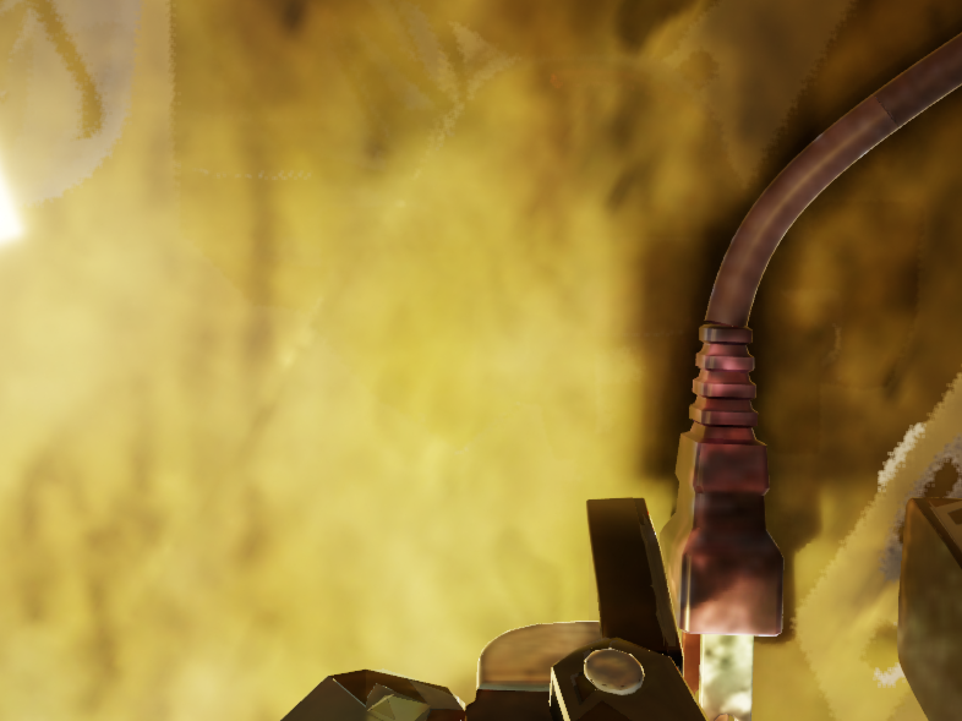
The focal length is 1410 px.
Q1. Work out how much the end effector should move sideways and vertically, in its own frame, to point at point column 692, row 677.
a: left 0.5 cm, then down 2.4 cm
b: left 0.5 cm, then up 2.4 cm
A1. a

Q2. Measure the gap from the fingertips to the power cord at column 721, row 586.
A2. 1.3 cm

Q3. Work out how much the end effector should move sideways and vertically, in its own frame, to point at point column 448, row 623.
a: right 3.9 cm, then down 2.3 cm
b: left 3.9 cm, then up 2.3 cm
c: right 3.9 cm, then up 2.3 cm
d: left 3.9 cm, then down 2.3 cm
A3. d

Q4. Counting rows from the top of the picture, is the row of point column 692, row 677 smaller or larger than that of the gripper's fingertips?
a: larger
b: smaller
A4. a

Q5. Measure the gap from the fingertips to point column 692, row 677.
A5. 3.2 cm

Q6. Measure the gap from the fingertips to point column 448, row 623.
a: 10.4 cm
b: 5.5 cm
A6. b

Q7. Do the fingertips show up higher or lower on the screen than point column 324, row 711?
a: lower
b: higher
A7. b

